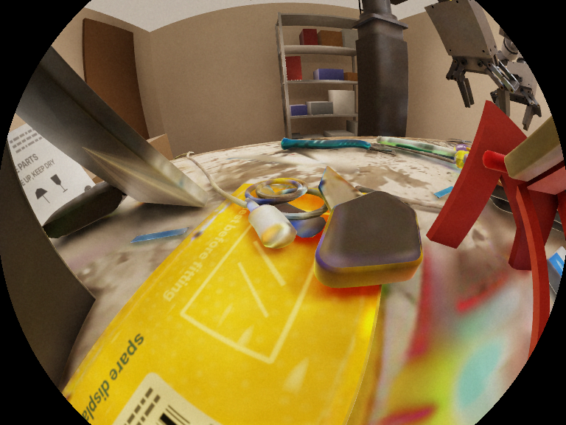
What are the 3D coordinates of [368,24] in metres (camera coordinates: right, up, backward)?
(0.268, 0.591, -0.376)

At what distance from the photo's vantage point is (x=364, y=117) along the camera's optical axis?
1.937ft

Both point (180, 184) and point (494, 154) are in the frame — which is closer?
point (494, 154)

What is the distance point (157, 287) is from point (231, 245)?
3.5 cm

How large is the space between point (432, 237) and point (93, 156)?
0.18 meters

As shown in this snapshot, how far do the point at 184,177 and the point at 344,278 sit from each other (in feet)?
0.30

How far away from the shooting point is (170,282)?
0.207 feet

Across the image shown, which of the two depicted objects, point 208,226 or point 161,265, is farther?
point 208,226

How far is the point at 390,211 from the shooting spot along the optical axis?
0.07m

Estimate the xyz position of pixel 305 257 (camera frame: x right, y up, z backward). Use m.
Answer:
(0.008, -0.016, -0.071)

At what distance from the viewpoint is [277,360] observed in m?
0.04

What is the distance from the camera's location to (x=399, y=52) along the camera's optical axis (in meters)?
0.40

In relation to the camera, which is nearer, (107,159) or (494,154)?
(494,154)

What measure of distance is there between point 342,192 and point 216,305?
0.233 ft

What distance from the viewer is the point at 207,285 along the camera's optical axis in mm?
62

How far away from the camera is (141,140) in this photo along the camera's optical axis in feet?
0.22

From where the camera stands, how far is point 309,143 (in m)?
0.20
